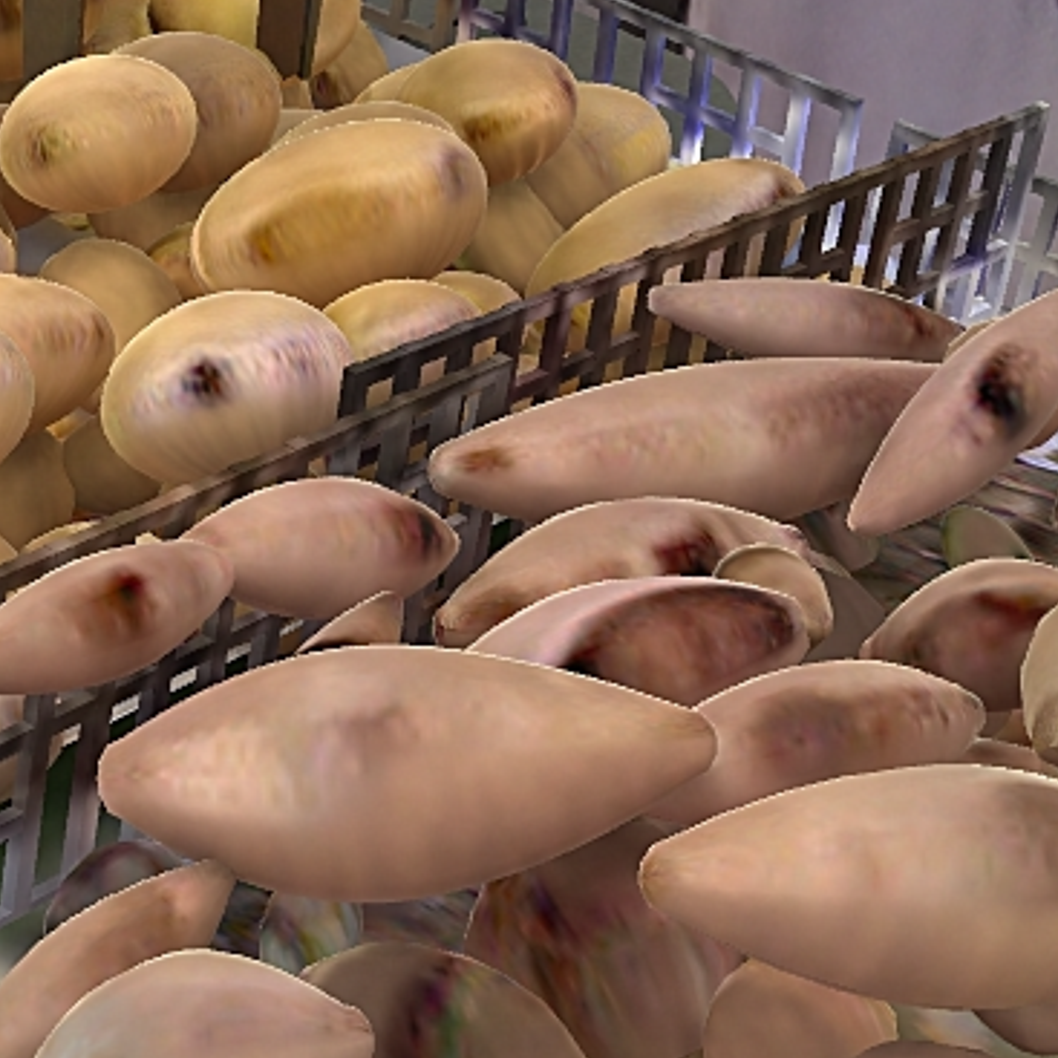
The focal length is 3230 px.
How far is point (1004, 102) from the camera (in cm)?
212.5
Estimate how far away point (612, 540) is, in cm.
80.3
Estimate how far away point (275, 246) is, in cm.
97.0
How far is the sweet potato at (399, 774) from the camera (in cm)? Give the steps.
Physical span ~ 12.9 cm
Edge pixels: (98, 774), (702, 774)
Span in the image = 702 - 98 = 604 px
Depth = focal length * physical span / span in the image = 3230 * 12.9 / 604 = 69.0 cm
